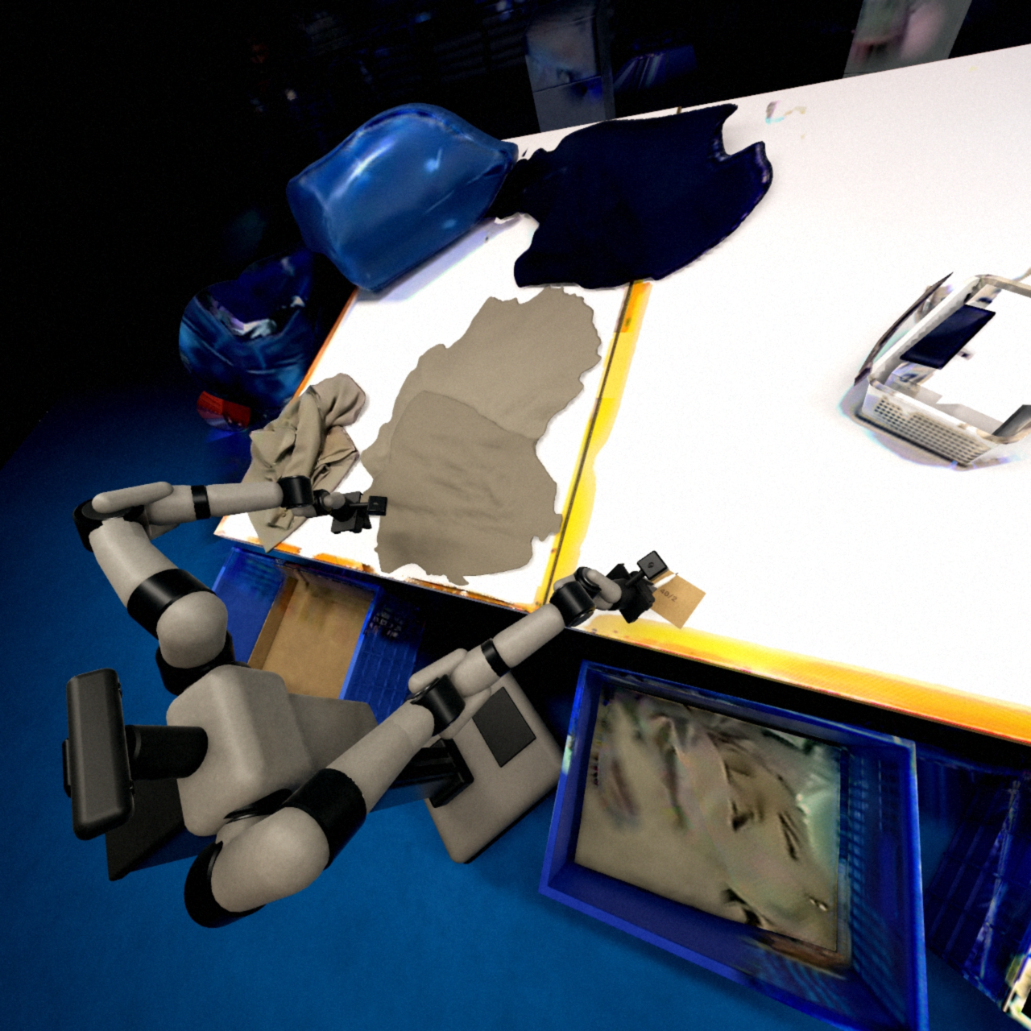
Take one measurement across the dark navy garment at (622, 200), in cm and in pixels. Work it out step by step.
Real span ≈ 75.1 cm
Opposite edges: (531, 215), (772, 178)
Span in the image = √((772 - 531)² + (215 - 178)²) = 244 px
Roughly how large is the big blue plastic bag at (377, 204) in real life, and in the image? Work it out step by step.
Real span ≈ 77.1 cm
Opposite edges: (314, 252), (479, 129)
Span in the image = √((479 - 314)² + (252 - 129)²) = 206 px
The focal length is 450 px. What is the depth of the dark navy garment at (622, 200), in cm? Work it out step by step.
Depth = focal length × real span / span in the image = 450 × 75.1 / 244 = 138.5 cm
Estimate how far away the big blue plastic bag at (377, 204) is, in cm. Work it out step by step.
Depth = focal length × real span / span in the image = 450 × 77.1 / 206 = 168.4 cm
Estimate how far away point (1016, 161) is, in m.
1.17
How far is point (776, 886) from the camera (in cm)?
120.8
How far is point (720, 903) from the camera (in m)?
1.19
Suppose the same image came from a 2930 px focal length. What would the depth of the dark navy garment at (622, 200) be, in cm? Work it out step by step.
Depth = focal length × real span / span in the image = 2930 × 75.1 / 244 = 901.8 cm
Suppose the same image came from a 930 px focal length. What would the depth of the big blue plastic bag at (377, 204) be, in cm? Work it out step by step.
Depth = focal length × real span / span in the image = 930 × 77.1 / 206 = 348.1 cm
